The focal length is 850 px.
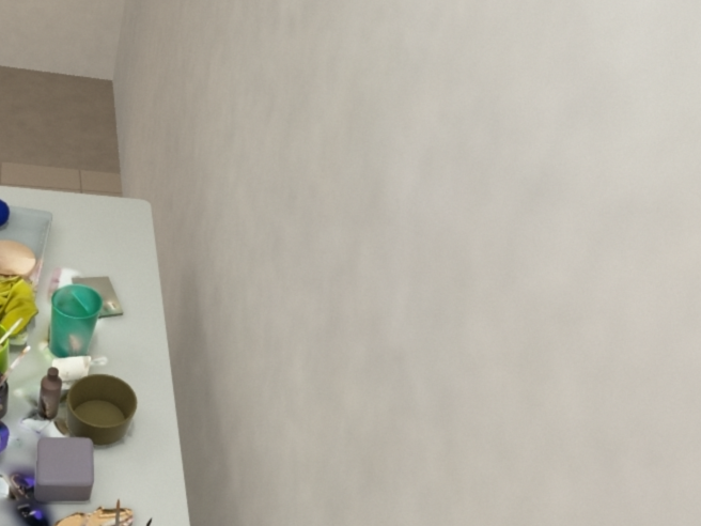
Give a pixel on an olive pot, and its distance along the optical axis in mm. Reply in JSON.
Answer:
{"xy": [105, 420], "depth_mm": 1375}

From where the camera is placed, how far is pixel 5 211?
1.625 meters

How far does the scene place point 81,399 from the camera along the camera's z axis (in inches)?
54.32

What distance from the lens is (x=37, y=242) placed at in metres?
1.651

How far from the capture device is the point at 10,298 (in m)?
1.461

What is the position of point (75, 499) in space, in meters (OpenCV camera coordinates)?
(-0.417, 0.356, 1.242)

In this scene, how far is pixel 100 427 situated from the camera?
4.261 ft

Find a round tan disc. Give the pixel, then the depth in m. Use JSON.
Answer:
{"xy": [2, 260], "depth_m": 1.555}

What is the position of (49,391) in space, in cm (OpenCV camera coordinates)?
(-48.1, 20.5, 130.4)

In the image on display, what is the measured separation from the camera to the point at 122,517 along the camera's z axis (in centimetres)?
124.5

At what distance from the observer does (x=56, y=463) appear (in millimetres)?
1232

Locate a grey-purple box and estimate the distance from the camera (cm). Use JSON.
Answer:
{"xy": [73, 479], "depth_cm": 122.1}

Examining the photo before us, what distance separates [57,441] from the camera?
1263mm
